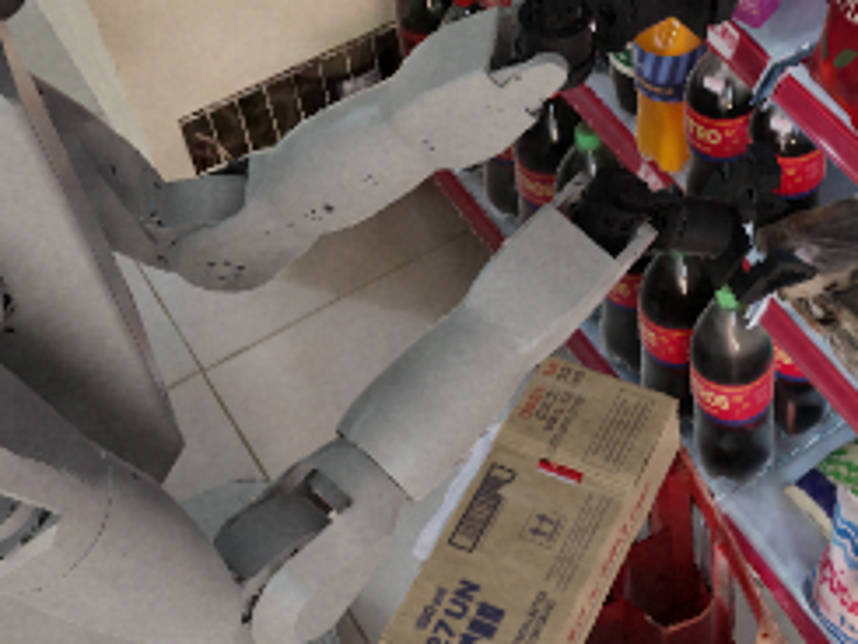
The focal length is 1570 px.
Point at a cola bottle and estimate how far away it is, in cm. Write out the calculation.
Pixel: (747, 421)
Edge pixels: (693, 392), (773, 392)
Apparent span = 773 − 693 = 80 px
True span ≈ 9.3 cm
Depth = focal length × true span ÷ apparent span = 1570 × 9.3 ÷ 80 = 182.5 cm
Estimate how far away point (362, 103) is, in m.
1.38
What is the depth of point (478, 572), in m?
1.61
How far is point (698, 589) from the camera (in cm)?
200.7
